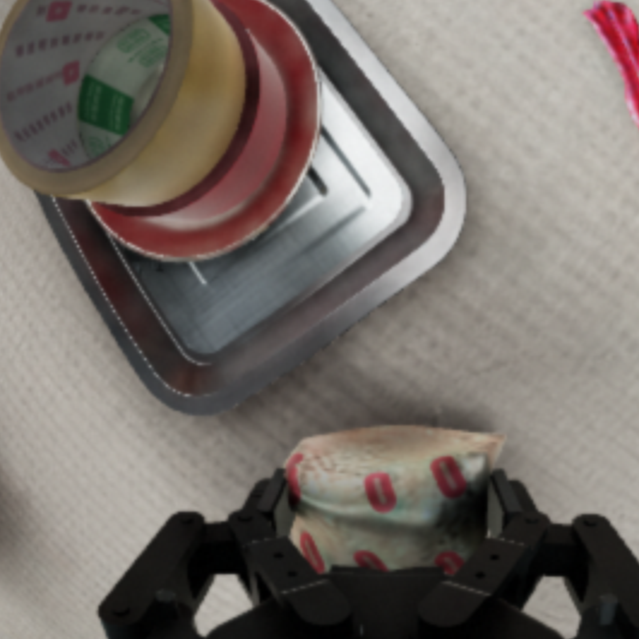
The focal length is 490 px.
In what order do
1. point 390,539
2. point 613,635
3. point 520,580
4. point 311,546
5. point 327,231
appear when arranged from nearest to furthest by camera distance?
point 613,635, point 520,580, point 390,539, point 311,546, point 327,231

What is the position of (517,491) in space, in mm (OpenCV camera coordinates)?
(70, 67, 168)

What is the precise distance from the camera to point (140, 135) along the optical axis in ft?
0.44

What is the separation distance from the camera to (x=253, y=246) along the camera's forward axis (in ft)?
0.77

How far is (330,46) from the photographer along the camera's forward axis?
0.665ft

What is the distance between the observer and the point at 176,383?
0.792 ft

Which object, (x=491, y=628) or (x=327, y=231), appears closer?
(x=491, y=628)

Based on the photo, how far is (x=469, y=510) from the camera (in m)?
0.17

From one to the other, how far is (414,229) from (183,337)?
0.418ft

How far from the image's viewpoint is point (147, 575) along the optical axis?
0.393 ft

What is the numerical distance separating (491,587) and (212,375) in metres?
0.17

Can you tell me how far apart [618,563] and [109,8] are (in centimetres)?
26.2

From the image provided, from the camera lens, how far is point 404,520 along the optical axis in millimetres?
169

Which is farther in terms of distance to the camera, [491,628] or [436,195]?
[436,195]

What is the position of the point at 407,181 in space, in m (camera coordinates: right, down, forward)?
(0.040, -0.063, 0.216)

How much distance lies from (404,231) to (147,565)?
0.17m

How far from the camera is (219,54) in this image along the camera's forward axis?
0.481 feet
